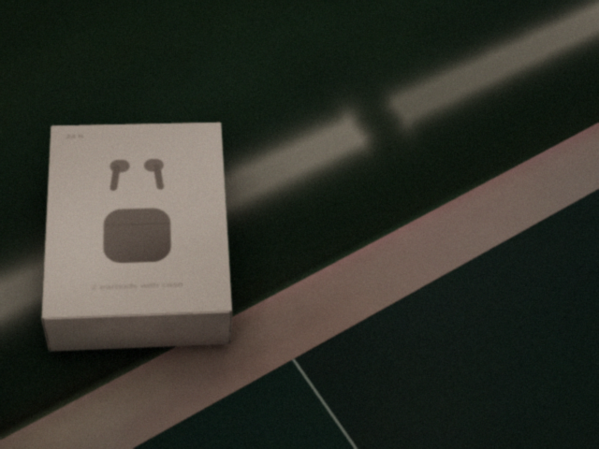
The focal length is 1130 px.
Are the camera and the spot at pixel 381,400 separated by more than 40in? No
How far is the spot at pixel 174,26 located from the spot at pixel 35,194 (inches)? Digits only. 6.2
So how far away from us is the spot at pixel 454,128 in this picture (inches)? Digits only. 28.3
How far would I have to move to get from the spot at pixel 381,400 to the spot at pixel 302,111 in a straight line (inches)? Digits only. 8.0
Is the gap between the camera and the spot at pixel 53,236 smaller than 10in? No
